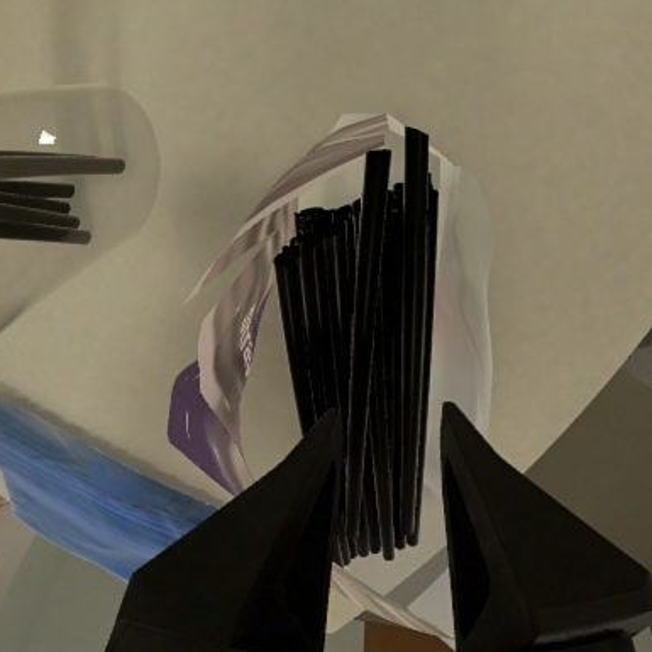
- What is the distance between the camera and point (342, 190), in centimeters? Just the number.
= 19.3
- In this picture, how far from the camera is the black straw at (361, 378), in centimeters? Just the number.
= 17.4
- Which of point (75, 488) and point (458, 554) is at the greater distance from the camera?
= point (75, 488)
